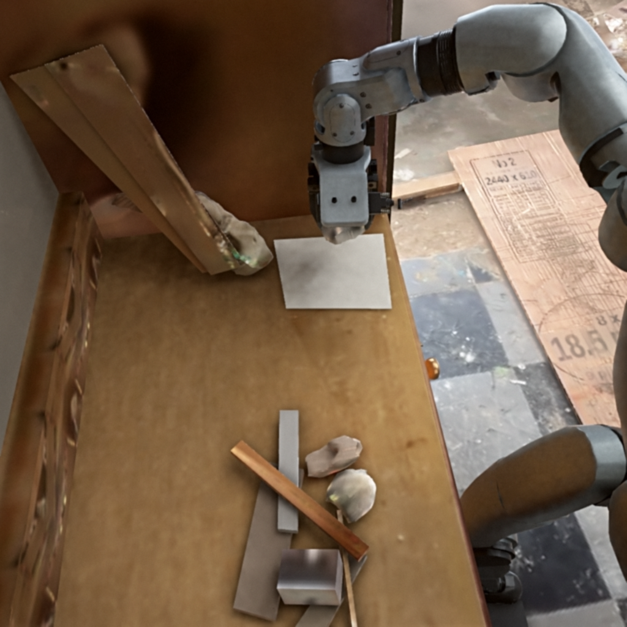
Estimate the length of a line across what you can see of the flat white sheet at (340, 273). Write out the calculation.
Real size ≈ 13.5 cm
Edges: (280, 277), (387, 270)
Size in pixels = √((387 − 280)² + (277 − 270)²) = 107 px
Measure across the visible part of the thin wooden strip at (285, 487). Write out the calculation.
Real size ≈ 16.4 cm
Edges: (236, 445), (364, 554)
Size in pixels = √((364 − 236)² + (554 − 445)²) = 168 px
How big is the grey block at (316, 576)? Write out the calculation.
Real size ≈ 5.7 cm
Edges: (278, 575), (342, 577)
Size in pixels = √((342 − 278)² + (577 − 575)²) = 64 px
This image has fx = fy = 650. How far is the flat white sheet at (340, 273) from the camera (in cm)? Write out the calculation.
Depth = focal length × real size / size in pixels = 650 × 13.5 / 107 = 82.0 cm
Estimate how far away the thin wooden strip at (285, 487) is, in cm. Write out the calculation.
Depth = focal length × real size / size in pixels = 650 × 16.4 / 168 = 63.5 cm
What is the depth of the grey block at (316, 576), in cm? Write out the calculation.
Depth = focal length × real size / size in pixels = 650 × 5.7 / 64 = 57.9 cm
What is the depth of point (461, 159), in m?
2.114
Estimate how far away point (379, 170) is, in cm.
85.1
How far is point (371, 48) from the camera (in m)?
0.715
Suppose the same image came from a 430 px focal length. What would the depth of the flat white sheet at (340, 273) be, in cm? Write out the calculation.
Depth = focal length × real size / size in pixels = 430 × 13.5 / 107 = 54.3 cm
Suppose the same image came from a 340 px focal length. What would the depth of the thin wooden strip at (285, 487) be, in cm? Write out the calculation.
Depth = focal length × real size / size in pixels = 340 × 16.4 / 168 = 33.2 cm
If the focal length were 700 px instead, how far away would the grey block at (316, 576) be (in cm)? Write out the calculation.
Depth = focal length × real size / size in pixels = 700 × 5.7 / 64 = 62.3 cm
